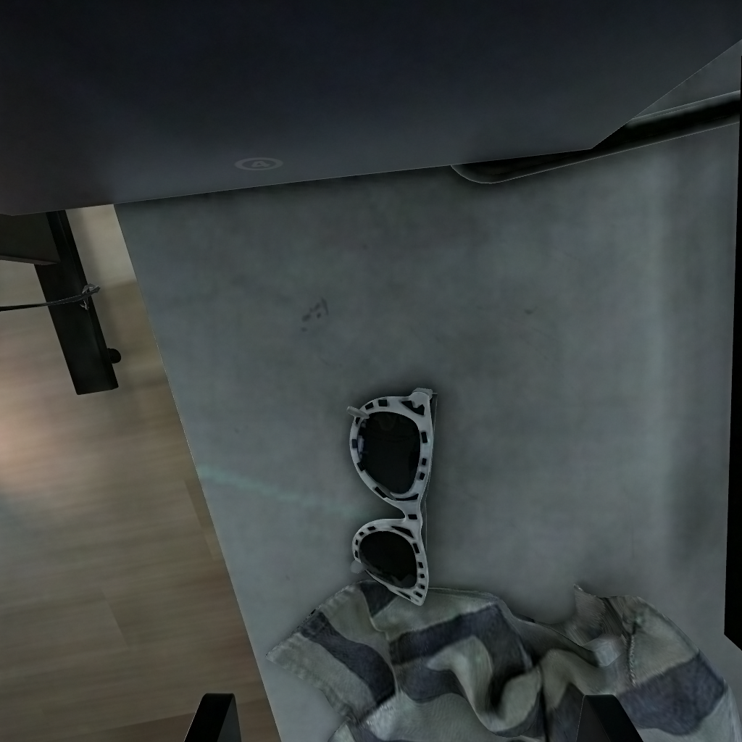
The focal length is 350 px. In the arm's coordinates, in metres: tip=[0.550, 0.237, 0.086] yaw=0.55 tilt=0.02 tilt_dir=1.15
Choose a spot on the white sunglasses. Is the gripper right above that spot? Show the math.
White sunglasses: at (387, 436)
Going straight down, the gripper lands at: (384, 483)
Offset right in the picture ≈ 0.000 m
Offset up in the picture ≈ 0.035 m
Picture right, in the arm's axes = (cos(yaw), sin(yaw)) = (cos(0.55), sin(0.55)) = (0.853, 0.523)
Picture up, in the arm's axes = (-sin(yaw), cos(yaw)) = (-0.523, 0.853)
Move = offset right · picture right + offset up · picture up = 0.000 · (0.853, 0.523) + 0.035 · (-0.523, 0.853) = (-0.018, 0.030) m
New position = tip + move = (0.550, 0.237) + (-0.018, 0.030) = (0.532, 0.267) m
Length of the move = √((-0.018)² + 0.030²) = 0.035 m
Lined up (within 0.02 m)? 0.035 ≥ 0.02, so no
